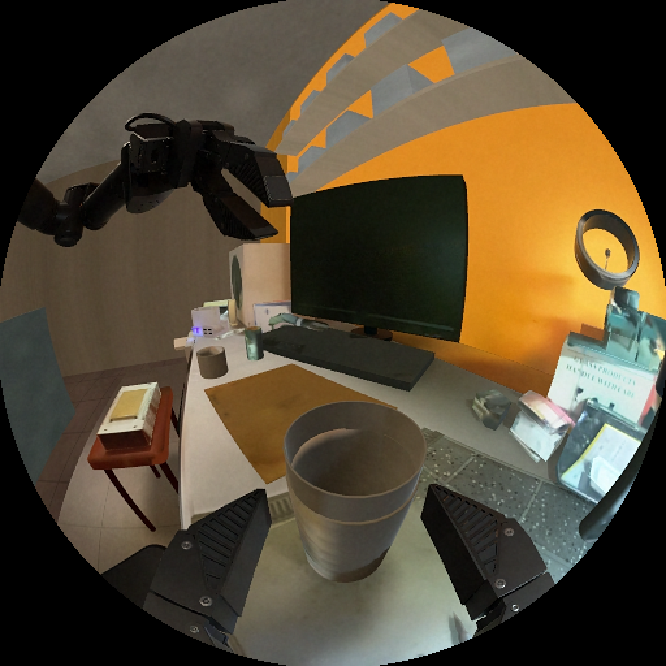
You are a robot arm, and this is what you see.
How far is the black keyboard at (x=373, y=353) displaced sideways from the gripper fingers?
=> Right 7.7 cm.
Should the end effector go left or right so it's aligned with the ring light?
=> Right.
In the left-right direction, how far is the spot at (x=207, y=351) from the fingers?
=> Left 26.1 cm.
Where does the spot at (x=219, y=355) sit laterally compared with the fingertips?
=> Left 21.6 cm.
